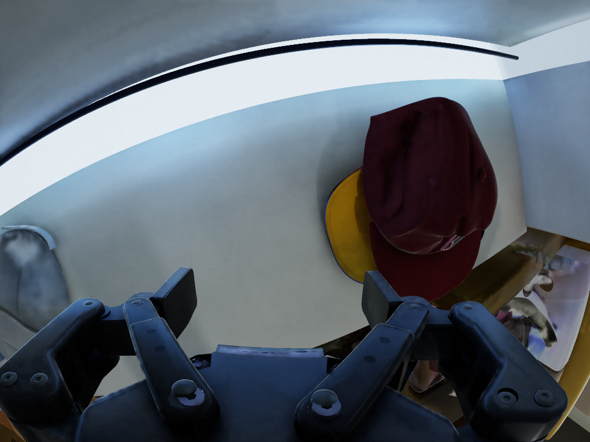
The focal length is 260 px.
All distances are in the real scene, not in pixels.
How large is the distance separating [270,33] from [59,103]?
223 millimetres

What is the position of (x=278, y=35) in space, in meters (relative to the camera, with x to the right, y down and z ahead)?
(-0.017, -0.190, 0.224)

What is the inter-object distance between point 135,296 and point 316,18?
265 mm

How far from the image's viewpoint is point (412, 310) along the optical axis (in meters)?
0.080

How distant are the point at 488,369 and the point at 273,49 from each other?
11.51 inches

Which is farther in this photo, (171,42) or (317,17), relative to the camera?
(317,17)

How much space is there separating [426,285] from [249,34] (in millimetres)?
352

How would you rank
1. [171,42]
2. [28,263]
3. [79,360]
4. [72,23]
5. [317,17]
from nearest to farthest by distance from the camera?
[79,360] → [72,23] → [171,42] → [317,17] → [28,263]

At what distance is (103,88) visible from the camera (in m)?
0.192

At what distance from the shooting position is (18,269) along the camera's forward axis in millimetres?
216

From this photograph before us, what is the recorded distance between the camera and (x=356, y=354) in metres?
0.055

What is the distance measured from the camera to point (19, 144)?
18.3cm

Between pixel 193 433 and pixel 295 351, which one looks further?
pixel 295 351

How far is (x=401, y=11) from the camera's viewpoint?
0.670 feet

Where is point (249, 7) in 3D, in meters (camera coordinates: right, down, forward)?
(-0.035, -0.165, 0.156)

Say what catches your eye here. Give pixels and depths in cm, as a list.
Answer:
- maroon cap [419, 221]: 21.4 cm

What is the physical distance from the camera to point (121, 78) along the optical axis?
193mm

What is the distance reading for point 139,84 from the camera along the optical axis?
21.0 centimetres
